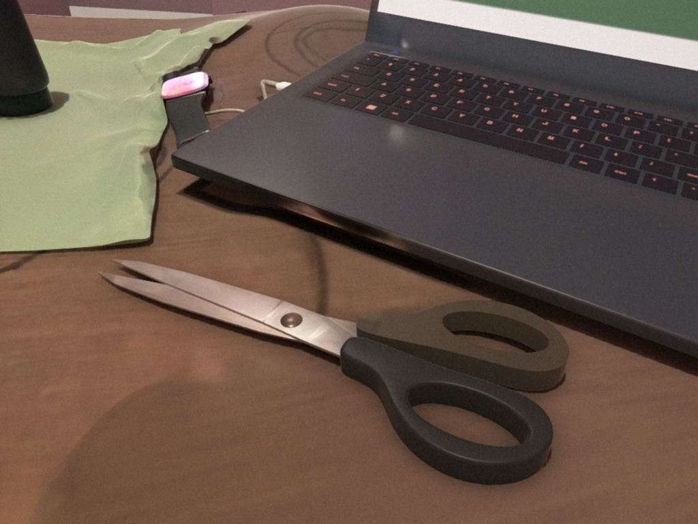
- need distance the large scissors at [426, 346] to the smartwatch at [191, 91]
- 293 mm.
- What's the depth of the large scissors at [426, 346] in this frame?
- 201 mm.
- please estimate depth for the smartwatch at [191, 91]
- 401 mm.
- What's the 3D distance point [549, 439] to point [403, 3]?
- 367 mm.
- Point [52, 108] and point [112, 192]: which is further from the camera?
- Point [52, 108].
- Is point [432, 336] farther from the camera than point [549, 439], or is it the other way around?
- Point [432, 336].
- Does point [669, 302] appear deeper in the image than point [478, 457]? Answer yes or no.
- Yes.
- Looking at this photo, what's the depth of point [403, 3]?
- 427 mm.
